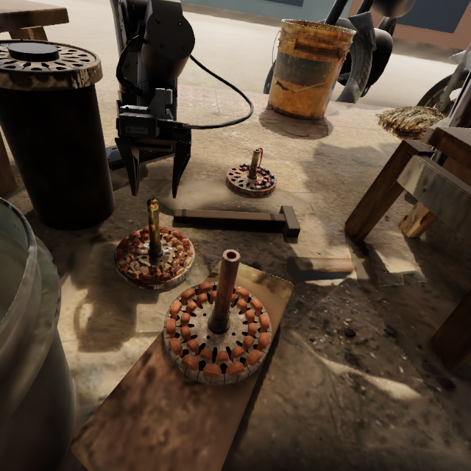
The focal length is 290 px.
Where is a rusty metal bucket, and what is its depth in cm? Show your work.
Location: (305, 66)
Edges: (288, 117), (319, 22)
Size in pixels = √((319 − 288)² + (117 − 22)²) = 100 px
Real size ≈ 38.5 cm
Depth = focal length × real size / size in pixels = 290 × 38.5 / 100 = 111.7 cm
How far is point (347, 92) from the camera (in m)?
1.420
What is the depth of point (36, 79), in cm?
36.1
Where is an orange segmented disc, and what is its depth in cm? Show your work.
Location: (221, 313)
Edges: (178, 370), (254, 296)
Size in pixels = √((254 − 178)² + (370 − 296)²) = 106 px
Real size ≈ 12.1 cm
Depth = focal length × real size / size in pixels = 290 × 12.1 / 106 = 33.1 cm
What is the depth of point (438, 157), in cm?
80.9
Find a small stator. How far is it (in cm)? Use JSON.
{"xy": [157, 248], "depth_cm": 48.5}
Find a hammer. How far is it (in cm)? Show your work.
Location: (188, 216)
Edges: (173, 221), (298, 221)
Size in pixels = 298 − 173 = 125 px
Real size ≈ 25.3 cm
Depth = focal length × real size / size in pixels = 290 × 25.3 / 125 = 58.7 cm
